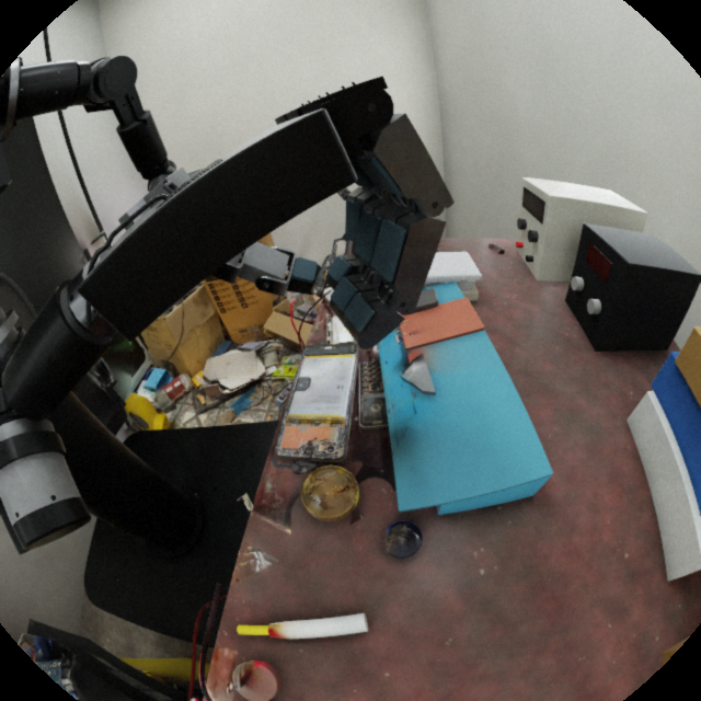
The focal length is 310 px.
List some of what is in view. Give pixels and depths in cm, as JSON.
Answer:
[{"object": "light blue slab", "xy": [455, 433], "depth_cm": 24.6}, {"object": "orange rectangular plate", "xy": [464, 315], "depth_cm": 34.5}, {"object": "opened phone", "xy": [313, 403], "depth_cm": 32.8}, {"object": "black box", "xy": [606, 294], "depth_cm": 28.3}, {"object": "blue round cap", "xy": [409, 541], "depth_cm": 20.9}, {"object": "yellow tin", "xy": [329, 496], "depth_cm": 24.9}]

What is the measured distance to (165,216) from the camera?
0.288 feet

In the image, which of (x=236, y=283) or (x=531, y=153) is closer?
(x=531, y=153)

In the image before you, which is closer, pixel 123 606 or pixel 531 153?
pixel 123 606

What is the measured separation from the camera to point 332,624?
159 mm

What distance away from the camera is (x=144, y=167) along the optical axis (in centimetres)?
47.8

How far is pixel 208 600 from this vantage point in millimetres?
425

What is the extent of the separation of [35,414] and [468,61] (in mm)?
1702

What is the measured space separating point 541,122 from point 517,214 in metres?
0.402

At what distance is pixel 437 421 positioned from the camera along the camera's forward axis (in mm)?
261

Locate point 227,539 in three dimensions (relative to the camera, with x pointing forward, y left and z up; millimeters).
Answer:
(531, 263, -403)

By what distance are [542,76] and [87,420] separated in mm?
1377

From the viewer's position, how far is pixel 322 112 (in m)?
0.088

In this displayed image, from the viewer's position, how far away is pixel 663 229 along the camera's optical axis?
364 millimetres

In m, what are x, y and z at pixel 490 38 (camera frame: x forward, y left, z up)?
(0.639, -0.534, 1.191)

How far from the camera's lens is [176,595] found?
0.427 meters

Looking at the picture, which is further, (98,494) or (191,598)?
(191,598)

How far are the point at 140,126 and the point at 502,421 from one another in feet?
2.499
